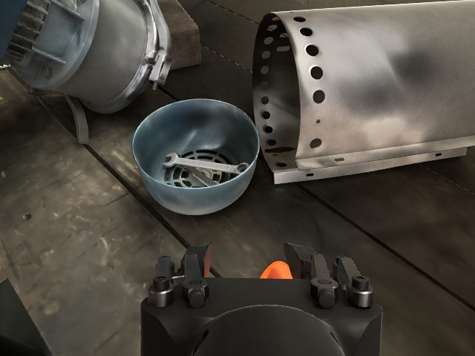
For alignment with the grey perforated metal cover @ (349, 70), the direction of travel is right.
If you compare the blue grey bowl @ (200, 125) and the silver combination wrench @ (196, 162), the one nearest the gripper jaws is the silver combination wrench.
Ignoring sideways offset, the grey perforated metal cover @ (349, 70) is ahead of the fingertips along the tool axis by 4.5 centimetres.
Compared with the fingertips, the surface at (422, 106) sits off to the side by 16.9 centimetres to the right.
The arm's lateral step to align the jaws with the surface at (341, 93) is 8.4 centimetres to the right.
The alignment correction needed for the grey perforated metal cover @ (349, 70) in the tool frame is 9.2 centimetres to the right and 14.5 centimetres up.
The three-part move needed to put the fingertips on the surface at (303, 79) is 5.0 centimetres to the right, 13.5 centimetres up and 3.7 centimetres forward.
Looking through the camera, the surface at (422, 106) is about 28.8 centimetres away.
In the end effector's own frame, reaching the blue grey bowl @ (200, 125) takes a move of 5.7 centimetres to the left, 11.0 centimetres up and 18.0 centimetres forward.
